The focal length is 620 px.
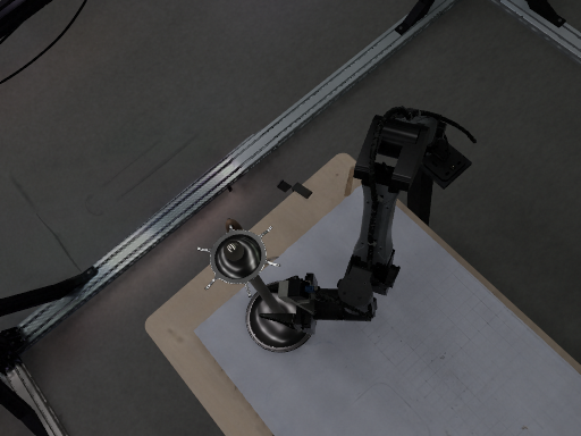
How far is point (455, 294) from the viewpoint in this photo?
124.6 cm

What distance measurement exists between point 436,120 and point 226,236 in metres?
0.512

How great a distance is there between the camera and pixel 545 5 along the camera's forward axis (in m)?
2.144

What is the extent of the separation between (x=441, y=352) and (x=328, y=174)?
467 millimetres

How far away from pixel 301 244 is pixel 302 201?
0.367ft

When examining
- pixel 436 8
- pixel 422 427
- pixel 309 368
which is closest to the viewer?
pixel 422 427

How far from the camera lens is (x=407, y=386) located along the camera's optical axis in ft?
3.916

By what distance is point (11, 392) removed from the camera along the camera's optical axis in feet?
6.133

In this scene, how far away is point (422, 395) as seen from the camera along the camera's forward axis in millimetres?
1183

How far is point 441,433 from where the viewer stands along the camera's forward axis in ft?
3.781

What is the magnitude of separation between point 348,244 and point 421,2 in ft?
4.121

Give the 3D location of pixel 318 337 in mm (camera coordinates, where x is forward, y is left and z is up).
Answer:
(1257, -56, -243)

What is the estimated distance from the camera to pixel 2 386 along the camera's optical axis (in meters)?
1.844

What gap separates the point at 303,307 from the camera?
3.513ft

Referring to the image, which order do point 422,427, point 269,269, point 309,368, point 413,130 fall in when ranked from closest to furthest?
point 413,130 → point 422,427 → point 309,368 → point 269,269

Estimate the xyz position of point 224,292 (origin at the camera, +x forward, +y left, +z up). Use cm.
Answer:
(134.9, 14.4, -16.2)

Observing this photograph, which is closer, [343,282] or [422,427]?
[343,282]

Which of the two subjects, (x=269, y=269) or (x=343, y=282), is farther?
(x=269, y=269)

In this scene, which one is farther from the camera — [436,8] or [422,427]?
[436,8]

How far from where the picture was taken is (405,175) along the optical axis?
0.959m

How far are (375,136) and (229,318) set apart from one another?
55.1 centimetres

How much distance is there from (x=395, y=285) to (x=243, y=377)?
1.184ft

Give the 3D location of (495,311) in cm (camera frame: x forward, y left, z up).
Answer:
(122.0, -40.3, -18.4)
